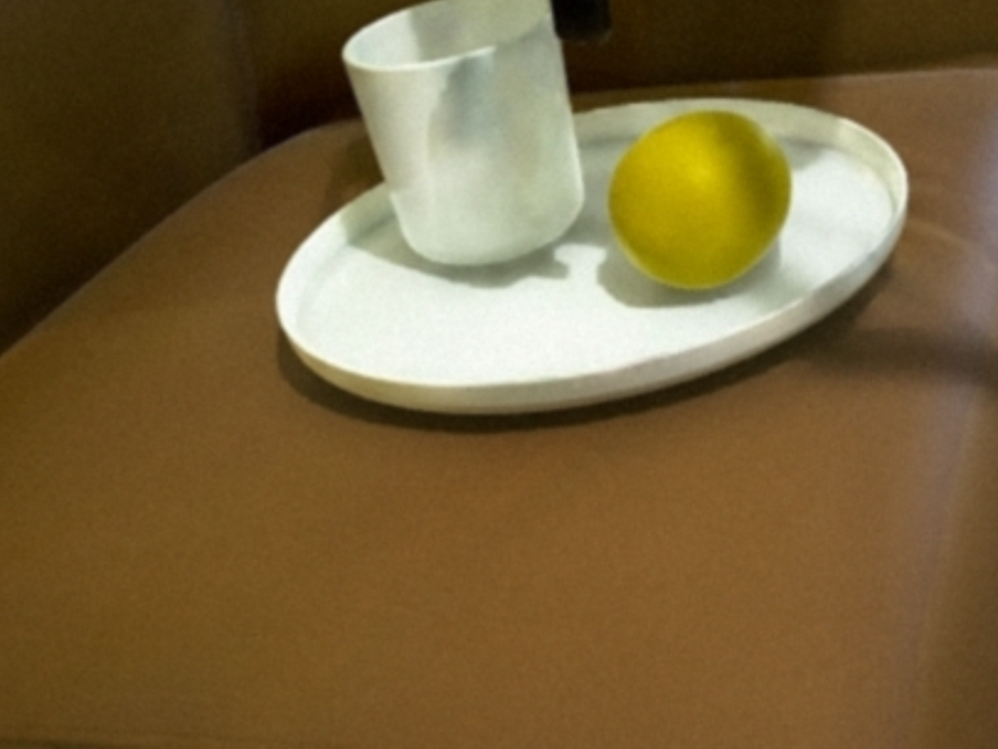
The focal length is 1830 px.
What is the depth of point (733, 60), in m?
1.051
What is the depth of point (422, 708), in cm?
56.7
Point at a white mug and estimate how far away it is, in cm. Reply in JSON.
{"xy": [489, 156], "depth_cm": 74.5}
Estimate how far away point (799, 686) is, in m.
0.541
